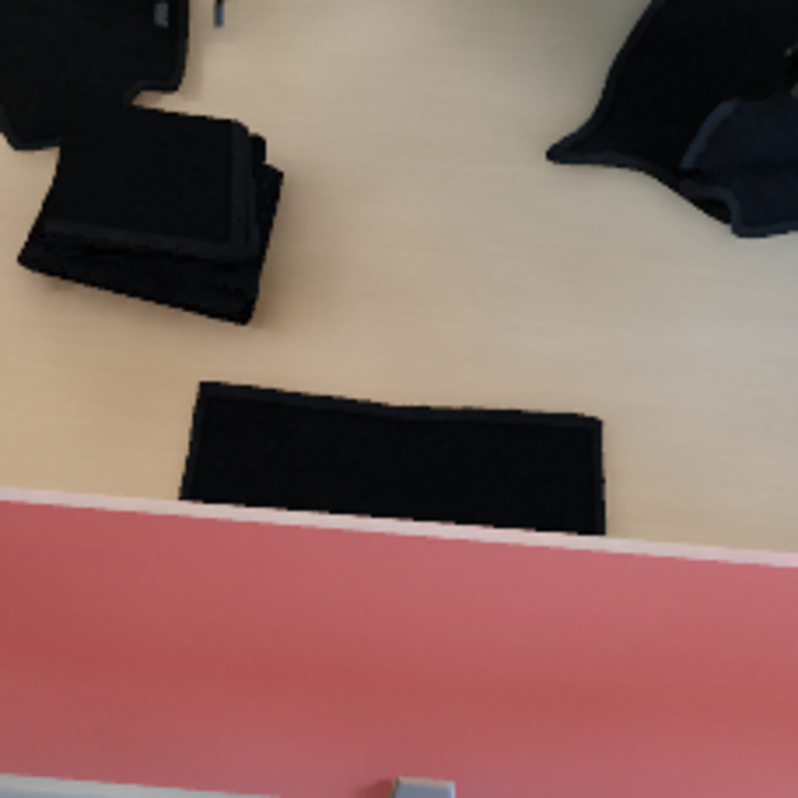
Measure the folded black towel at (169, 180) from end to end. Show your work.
Actual span: about 15.5 cm
Endpoints: (56, 168), (254, 190)
Apparent span = sqrt((254 - 56)^2 + (190 - 168)^2) = 199 px
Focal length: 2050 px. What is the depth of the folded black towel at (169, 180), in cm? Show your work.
Depth = focal length * actual span / apparent span = 2050 * 15.5 / 199 = 159.7 cm
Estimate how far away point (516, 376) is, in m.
1.59
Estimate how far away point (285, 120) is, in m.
1.75
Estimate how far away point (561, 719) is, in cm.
116.5
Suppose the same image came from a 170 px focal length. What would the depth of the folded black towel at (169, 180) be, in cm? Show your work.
Depth = focal length * actual span / apparent span = 170 * 15.5 / 199 = 13.2 cm
